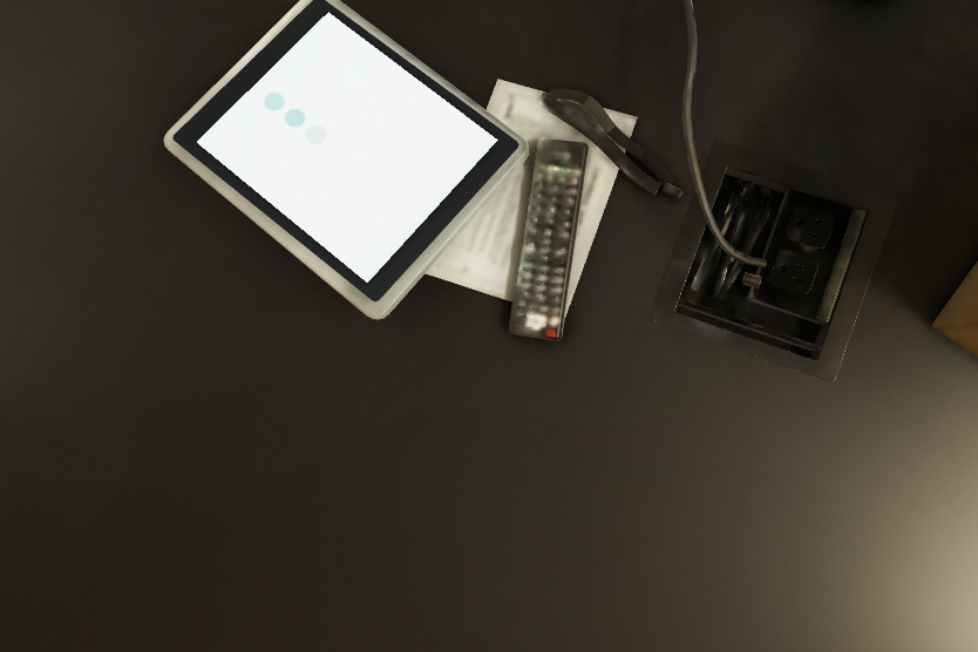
How far apart, point to point, are the tablet at pixel x=352, y=185 and the remote control at pixel x=552, y=274? A rough figure will do.
Roughly 19 centimeters

teleop here, will the tablet at pixel x=352, y=185 fit between the pads at 13 centimeters open?
No

How wide is the remote control at pixel x=552, y=274 from the gripper's point of view? A rough figure will do.
Roughly 5 centimeters

Can u tell how long the remote control at pixel x=552, y=274 is
A rough figure will do.
Roughly 17 centimeters

What depth does the camera see the tablet at pixel x=352, y=185 at? A rough figure will do.
Roughly 58 centimeters

Quick one: depth of the remote control at pixel x=552, y=274? A rough figure will do.
Roughly 60 centimeters

